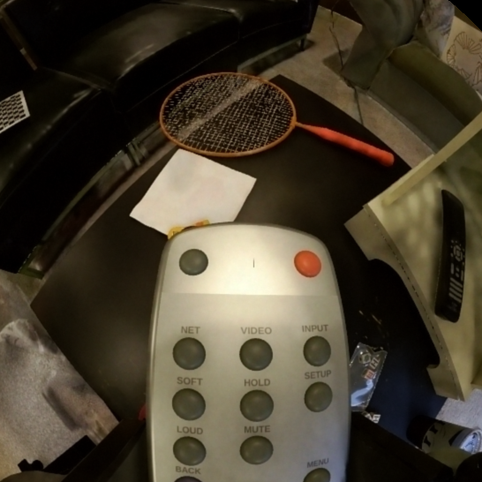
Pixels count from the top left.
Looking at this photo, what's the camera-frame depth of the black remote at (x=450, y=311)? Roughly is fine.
0.25 m
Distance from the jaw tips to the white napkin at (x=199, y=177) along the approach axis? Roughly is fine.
0.33 m
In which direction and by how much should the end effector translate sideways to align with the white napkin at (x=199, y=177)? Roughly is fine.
left: 0.04 m
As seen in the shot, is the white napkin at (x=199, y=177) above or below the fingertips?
above
